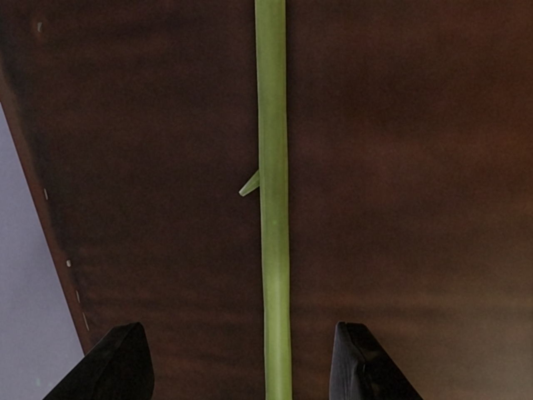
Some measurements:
### How far forward of the tool tip is the spot at pixel (389, 305), along the tool axis?
Roughly 32mm.

### what's the forward distance to the spot at pixel (213, 137) from the fingertips along the gripper's axis
Roughly 57mm.

### Sighting down the gripper, is the spot at pixel (321, 121) within 40mm of that line? Reply YES or NO.
YES.

### Along the gripper's forward direction, how far do the fingertips have left to the spot at pixel (321, 121)?
Roughly 47mm.

### Need to know: does aligning with the spot at pixel (389, 305) require a leftward move of the jaws? Reply YES or NO.
NO.

